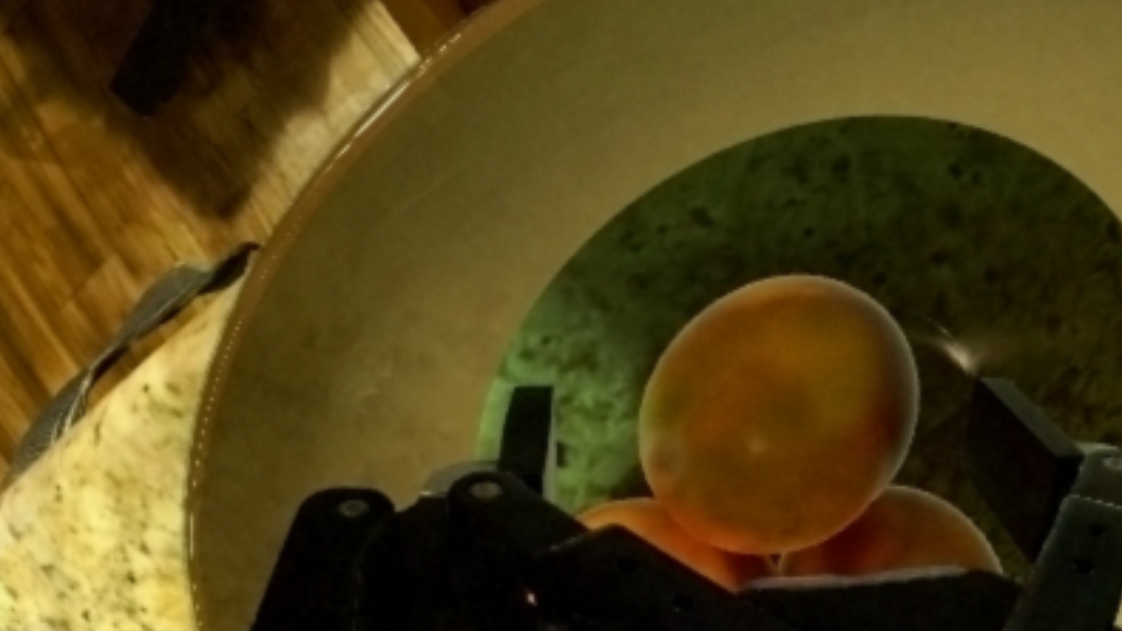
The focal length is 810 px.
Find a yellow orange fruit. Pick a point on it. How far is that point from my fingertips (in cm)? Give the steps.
Where the fingertips would meet: pixel (758, 402), depth: about 17.0 cm
Yellow orange fruit: pixel (796, 459), depth: about 14.4 cm
Forward = object depth - fingertip depth = 14.4 - 17.0 = -2.6 cm
Right of the fingertips: about 0.3 cm
Down from the fingertips: about 0.6 cm
Total distance = sqrt(forward^2 + right^2 + down^2) = sqrt((-2.6)^2 + 0.3^2 + 0.6^2) = 2.7 cm
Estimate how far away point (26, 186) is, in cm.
111.5
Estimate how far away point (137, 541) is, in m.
0.235
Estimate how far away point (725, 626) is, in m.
0.076
